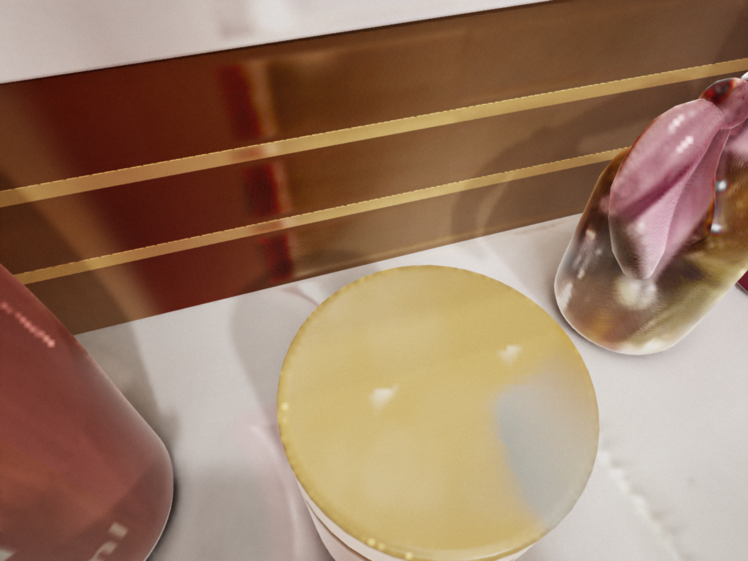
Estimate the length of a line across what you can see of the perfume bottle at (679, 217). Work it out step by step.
True size ≈ 5.7 cm
Edge pixels: (614, 157), (742, 275)
Apparent size = sqrt((742 - 614)^2 + (275 - 157)^2) = 174 px
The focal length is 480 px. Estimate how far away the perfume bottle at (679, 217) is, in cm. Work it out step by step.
Distance from the camera = focal length * true size / apparent size = 480 * 5.7 / 174 = 15.7 cm
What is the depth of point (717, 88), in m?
0.132
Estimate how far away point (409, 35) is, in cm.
15.8
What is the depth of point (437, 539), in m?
0.094
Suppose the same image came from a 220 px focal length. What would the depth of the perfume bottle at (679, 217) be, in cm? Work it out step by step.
Distance from the camera = focal length * true size / apparent size = 220 * 5.7 / 174 = 7.2 cm
